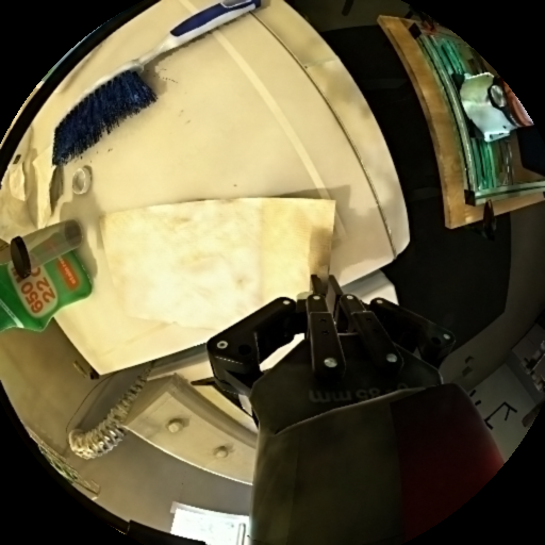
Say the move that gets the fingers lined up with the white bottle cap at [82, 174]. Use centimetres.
Left by 28.9cm, up by 12.8cm.
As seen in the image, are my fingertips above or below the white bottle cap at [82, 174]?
Below.
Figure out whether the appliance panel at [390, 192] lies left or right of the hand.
Right.
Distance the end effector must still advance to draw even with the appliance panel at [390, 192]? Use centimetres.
3.9cm.
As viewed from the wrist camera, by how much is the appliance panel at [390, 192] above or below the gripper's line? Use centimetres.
Up by 8.1cm.
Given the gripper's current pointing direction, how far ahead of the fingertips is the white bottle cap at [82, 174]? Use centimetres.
3.8cm.
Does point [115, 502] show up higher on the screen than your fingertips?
No.
